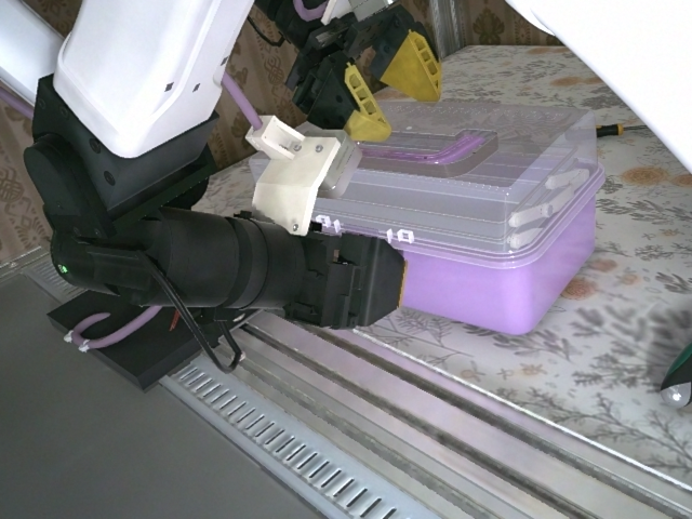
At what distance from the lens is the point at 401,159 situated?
1.587 feet

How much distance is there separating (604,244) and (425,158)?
186mm

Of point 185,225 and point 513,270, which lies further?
point 513,270

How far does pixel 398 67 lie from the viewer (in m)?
0.585

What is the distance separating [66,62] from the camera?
0.286m

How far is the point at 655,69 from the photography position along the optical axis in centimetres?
15.1

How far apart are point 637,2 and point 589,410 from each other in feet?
1.013

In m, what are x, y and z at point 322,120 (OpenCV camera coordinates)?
(-0.019, -0.114, 0.535)

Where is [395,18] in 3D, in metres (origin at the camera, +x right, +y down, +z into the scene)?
(0.042, -0.207, 0.561)

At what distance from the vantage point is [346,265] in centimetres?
41.8

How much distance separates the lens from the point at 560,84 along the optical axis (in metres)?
0.906

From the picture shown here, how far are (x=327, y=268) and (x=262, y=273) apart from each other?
0.143ft

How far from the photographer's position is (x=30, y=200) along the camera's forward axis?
823 mm

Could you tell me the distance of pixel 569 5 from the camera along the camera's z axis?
151 millimetres

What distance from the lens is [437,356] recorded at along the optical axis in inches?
18.69

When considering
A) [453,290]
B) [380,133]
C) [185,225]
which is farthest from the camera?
[380,133]

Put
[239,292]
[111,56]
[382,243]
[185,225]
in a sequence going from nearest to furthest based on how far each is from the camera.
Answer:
1. [111,56]
2. [185,225]
3. [239,292]
4. [382,243]

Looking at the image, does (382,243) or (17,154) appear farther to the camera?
(17,154)

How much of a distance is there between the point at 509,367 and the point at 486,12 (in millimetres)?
898

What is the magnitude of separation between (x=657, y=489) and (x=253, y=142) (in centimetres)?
31.8

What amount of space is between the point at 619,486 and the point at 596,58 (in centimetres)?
28.4

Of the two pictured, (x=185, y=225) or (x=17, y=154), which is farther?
(x=17, y=154)

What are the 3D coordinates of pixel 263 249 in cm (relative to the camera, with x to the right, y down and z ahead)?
(-5.0, -0.6, 39.5)
